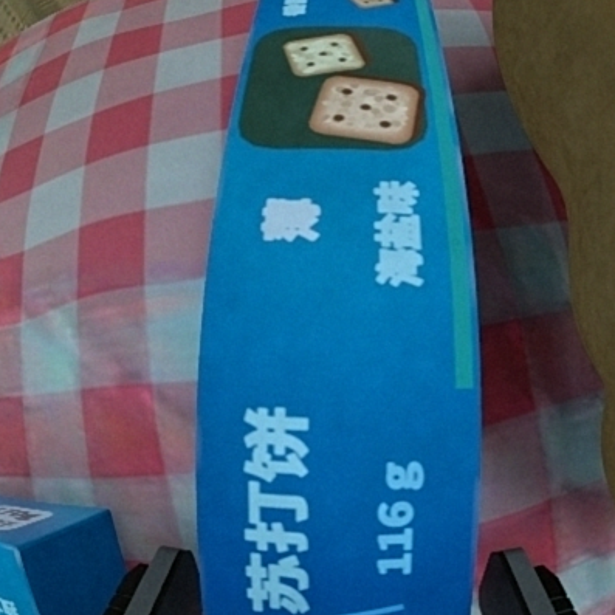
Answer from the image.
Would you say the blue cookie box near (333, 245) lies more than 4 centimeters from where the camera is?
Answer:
yes
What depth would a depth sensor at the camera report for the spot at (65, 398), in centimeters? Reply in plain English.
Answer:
Looks like 12.6 centimeters.
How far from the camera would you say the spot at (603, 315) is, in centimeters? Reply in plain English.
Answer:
I'd estimate 6.3 centimeters.
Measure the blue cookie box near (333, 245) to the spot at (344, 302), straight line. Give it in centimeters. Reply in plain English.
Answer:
I'd say 1.1 centimeters.
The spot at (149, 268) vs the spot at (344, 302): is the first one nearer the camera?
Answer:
no
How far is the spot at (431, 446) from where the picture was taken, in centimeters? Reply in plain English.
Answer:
Roughly 6.6 centimeters from the viewpoint.
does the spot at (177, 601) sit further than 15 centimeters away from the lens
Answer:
no
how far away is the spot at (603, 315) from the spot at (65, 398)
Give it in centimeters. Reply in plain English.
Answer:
Looks like 16.1 centimeters.
